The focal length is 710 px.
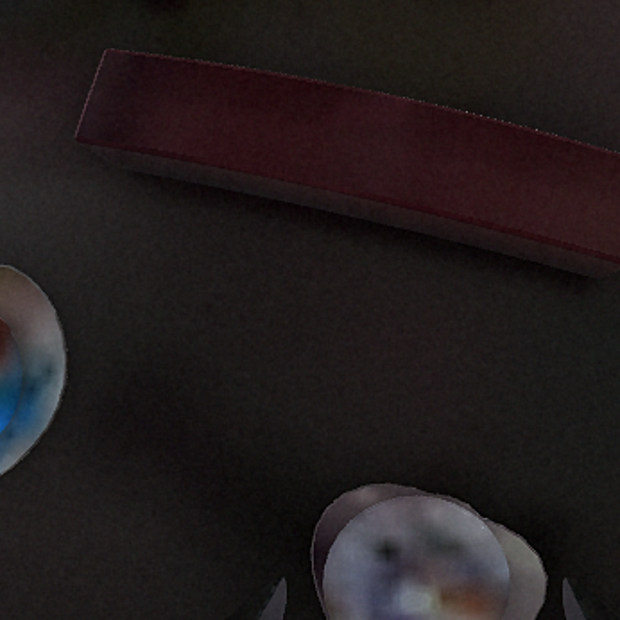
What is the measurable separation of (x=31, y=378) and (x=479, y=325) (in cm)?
13.5

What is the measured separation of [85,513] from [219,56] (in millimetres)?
143

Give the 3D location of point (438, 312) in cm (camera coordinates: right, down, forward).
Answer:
(3.5, 0.1, 18.9)

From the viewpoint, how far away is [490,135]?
0.528 feet

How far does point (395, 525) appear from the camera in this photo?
0.598 feet

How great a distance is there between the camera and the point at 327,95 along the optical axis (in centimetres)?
16.8

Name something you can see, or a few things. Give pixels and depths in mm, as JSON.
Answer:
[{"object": "blue orange rounded disc", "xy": [2, 395], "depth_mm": 207}, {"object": "dark red case", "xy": [567, 199], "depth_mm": 157}]

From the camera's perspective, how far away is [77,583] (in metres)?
0.202

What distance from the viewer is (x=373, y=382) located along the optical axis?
191 mm

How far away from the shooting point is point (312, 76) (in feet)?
0.659

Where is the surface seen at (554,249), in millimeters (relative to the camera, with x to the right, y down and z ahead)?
(58, -15, 161)

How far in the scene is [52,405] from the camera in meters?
0.205

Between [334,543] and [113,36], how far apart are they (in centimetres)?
17.0

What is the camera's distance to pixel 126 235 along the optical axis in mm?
207
